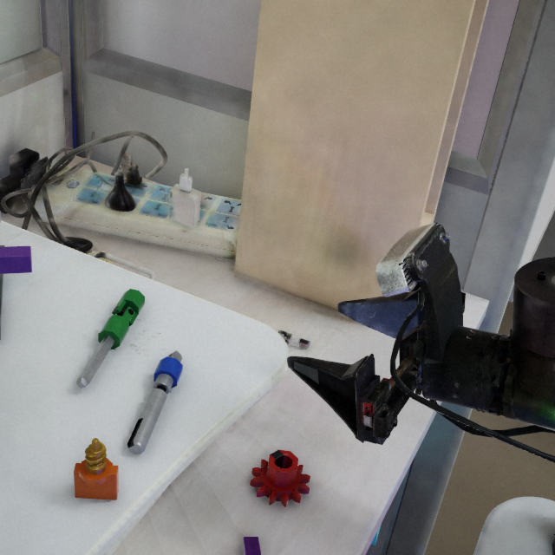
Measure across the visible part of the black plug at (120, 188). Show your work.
Actual size ≈ 4.6 cm
Edge pixels: (120, 171), (120, 211)
Apparent size = 211 - 171 = 40 px
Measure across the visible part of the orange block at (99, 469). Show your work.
Actual size ≈ 3.0 cm
Edge pixels: (74, 469), (118, 469)
Apparent size = 118 - 74 = 44 px
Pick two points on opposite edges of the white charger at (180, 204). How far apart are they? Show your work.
Actual size ≈ 3.6 cm
Edge pixels: (169, 204), (200, 206)
Apparent size = sqrt((200 - 169)^2 + (206 - 204)^2) = 31 px
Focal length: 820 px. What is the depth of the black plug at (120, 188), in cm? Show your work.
Distance from the camera = focal length * actual size / apparent size = 820 * 4.6 / 40 = 94.3 cm
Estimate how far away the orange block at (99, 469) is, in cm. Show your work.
Distance from the camera = focal length * actual size / apparent size = 820 * 3.0 / 44 = 55.9 cm
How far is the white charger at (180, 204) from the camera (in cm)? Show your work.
Distance from the camera = focal length * actual size / apparent size = 820 * 3.6 / 31 = 95.2 cm
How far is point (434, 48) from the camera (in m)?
0.72
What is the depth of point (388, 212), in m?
0.82
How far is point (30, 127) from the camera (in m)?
1.04
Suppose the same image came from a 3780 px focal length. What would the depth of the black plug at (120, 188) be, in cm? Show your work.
Distance from the camera = focal length * actual size / apparent size = 3780 * 4.6 / 40 = 434.7 cm
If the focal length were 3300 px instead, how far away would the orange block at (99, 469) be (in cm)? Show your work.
Distance from the camera = focal length * actual size / apparent size = 3300 * 3.0 / 44 = 225.0 cm
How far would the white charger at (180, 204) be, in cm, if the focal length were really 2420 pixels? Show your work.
Distance from the camera = focal length * actual size / apparent size = 2420 * 3.6 / 31 = 281.0 cm
